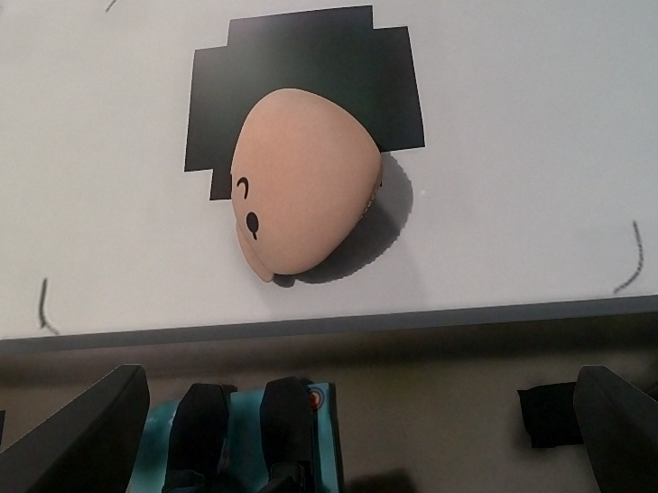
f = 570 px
Depth to the rounded peach-colored toy, please. 10.0 in
By how much, and which way, is the rounded peach-colored toy off to the side of the gripper? left 1.0 in
Is the spot at pixel [415, 320] still farther away than 4 in along the line the tool tip is pointing? True or false? true
Work out how the tool tip must move in its own frame to touch the spot at pixel [19, 39]. left 9.6 in, up 0.8 in, forward 13.8 in
Quick one: lateral offset from the jaws to the spot at pixel [415, 320]? right 1.4 in
